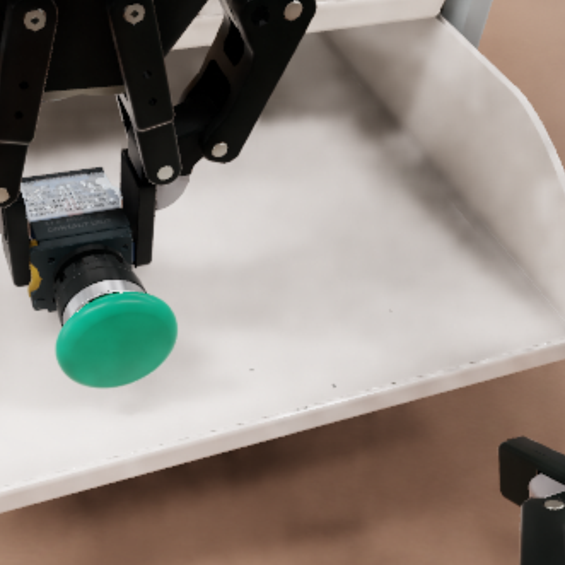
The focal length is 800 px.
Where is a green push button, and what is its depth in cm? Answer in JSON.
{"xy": [94, 301], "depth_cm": 23.8}
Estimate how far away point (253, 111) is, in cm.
24.7
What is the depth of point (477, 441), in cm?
38.5
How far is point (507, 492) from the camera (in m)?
0.276
